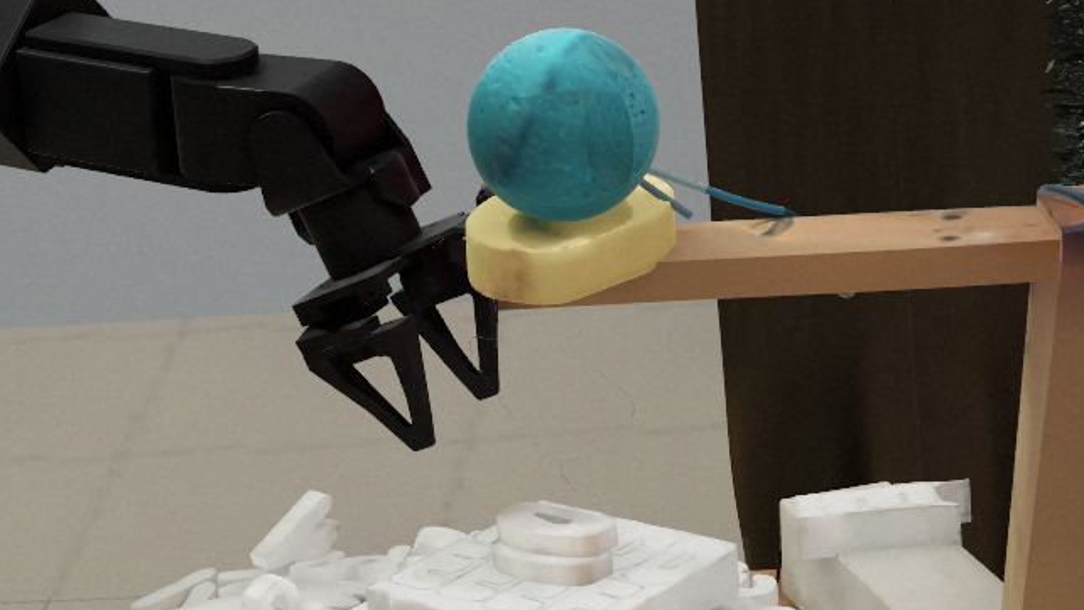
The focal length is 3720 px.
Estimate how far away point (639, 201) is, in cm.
167.5
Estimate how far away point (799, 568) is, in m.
2.116
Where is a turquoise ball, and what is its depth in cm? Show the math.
Pixel: (532, 139)
Endpoints: (466, 125), (659, 125)
Size in pixels = 659 - 466 = 193 px
Physical size: about 8.5 cm
Distance = focal length * physical size / size in pixels = 3720 * 8.5 / 193 = 163.8 cm
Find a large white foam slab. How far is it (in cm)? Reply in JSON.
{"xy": [444, 592], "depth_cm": 201.5}
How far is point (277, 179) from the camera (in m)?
2.012
